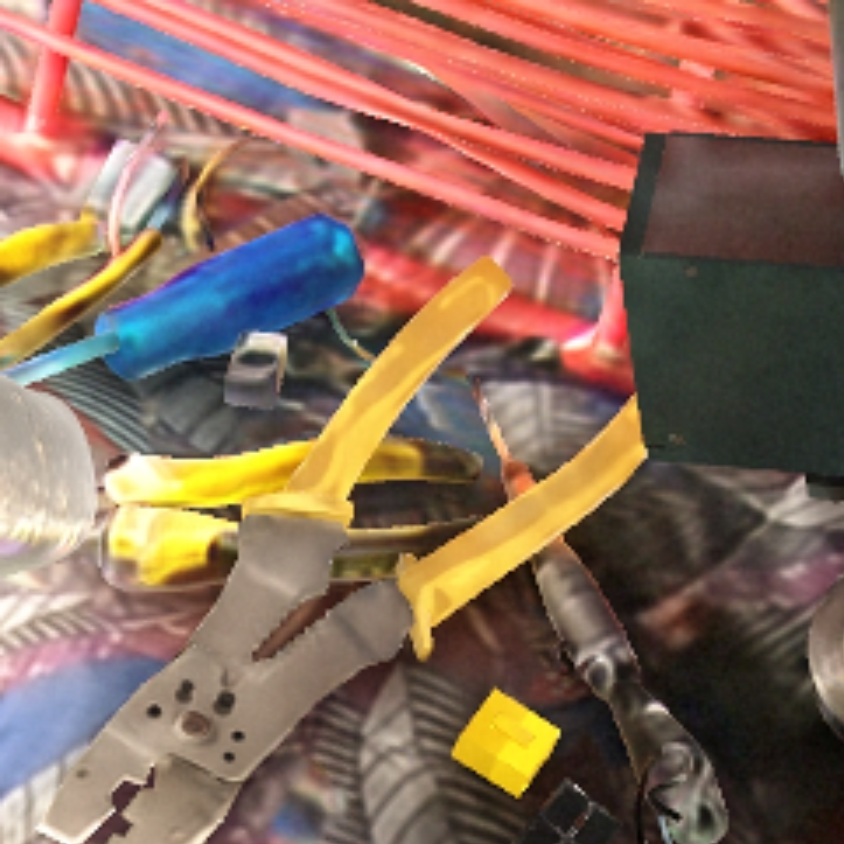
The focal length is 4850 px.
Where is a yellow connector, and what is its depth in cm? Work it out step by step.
Location: (509, 737)
Edges: (473, 721), (541, 766)
Apparent span = sqrt((541 - 473)^2 + (766 - 721)^2) = 82 px
Real span ≈ 2.3 cm
Distance = focal length * real span / apparent span = 4850 * 2.3 / 82 = 136.0 cm
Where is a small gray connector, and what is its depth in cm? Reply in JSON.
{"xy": [243, 386], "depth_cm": 142.9}
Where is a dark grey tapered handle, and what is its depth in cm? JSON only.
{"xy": [558, 569], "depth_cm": 138.3}
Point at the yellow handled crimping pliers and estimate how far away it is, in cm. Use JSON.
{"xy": [218, 733], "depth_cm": 132.3}
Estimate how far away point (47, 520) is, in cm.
101.1
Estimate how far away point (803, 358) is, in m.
1.24
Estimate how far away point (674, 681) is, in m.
1.38
